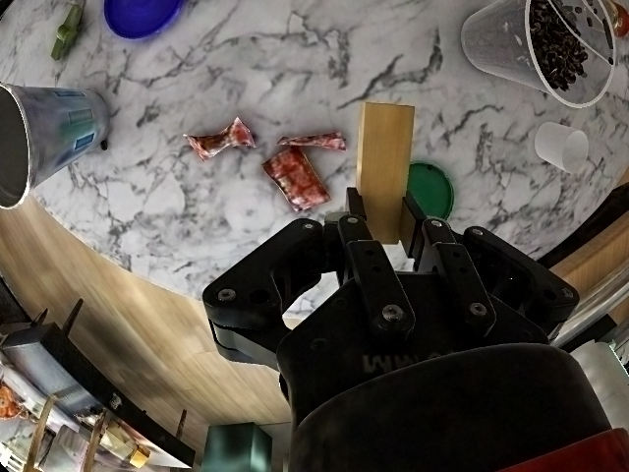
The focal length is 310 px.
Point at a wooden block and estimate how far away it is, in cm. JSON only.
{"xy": [390, 180], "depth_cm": 15.1}
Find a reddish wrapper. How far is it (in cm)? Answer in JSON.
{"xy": [286, 164], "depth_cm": 27.0}
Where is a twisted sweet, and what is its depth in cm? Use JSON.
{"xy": [211, 147], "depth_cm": 24.6}
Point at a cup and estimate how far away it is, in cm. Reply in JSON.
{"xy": [486, 32], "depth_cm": 17.0}
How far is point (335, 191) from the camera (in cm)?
29.3
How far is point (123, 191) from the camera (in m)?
0.282
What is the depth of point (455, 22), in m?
0.213
